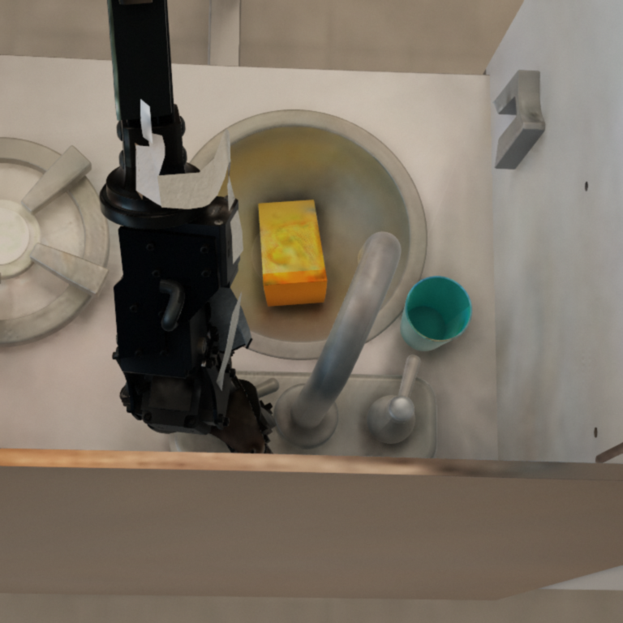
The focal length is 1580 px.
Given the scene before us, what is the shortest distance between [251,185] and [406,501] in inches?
13.66

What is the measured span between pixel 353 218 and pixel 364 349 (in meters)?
0.108

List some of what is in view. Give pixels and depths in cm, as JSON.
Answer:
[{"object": "tap handle", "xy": [399, 421], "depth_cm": 90.9}, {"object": "spout", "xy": [363, 307], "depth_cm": 81.2}, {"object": "teal cup", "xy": [432, 302], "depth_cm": 97.9}]

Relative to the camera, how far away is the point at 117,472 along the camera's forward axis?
0.662 metres

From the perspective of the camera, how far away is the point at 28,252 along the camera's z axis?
37.67 inches

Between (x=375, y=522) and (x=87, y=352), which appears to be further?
(x=87, y=352)

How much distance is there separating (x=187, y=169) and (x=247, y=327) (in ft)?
0.288

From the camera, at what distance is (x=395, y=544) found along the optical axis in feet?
3.123

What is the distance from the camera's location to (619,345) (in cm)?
73.2

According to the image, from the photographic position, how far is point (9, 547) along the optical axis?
98.5 centimetres

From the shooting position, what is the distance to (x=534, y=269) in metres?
0.895

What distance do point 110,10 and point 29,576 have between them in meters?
0.673

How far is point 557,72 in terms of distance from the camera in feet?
2.820

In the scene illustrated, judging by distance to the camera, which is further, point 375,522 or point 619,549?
point 619,549

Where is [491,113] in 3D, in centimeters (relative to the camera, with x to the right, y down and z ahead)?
(11.6, -12.7, 102.0)

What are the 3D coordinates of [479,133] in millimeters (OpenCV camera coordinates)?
(109, -115, 1020)

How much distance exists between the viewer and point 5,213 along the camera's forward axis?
37.72 inches
